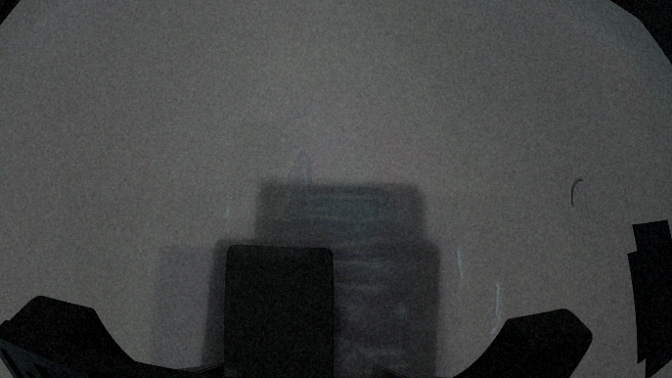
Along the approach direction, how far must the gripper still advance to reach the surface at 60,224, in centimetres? about 5.3 cm
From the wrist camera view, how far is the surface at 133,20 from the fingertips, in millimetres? about 359 mm
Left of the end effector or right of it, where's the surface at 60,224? left
